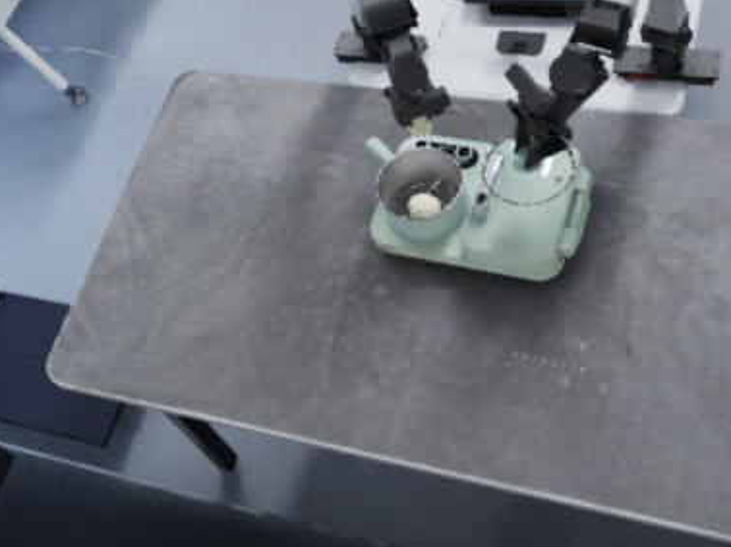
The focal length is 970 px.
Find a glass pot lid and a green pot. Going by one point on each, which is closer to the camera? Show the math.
Glass pot lid: at (497, 178), depth ≈ 162.2 cm
Green pot: at (393, 176), depth ≈ 179.7 cm
Compare the depths: 162.2 < 179.7
Answer: glass pot lid
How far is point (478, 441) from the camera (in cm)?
158.6
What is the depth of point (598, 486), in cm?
150.3
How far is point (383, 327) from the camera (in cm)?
174.3
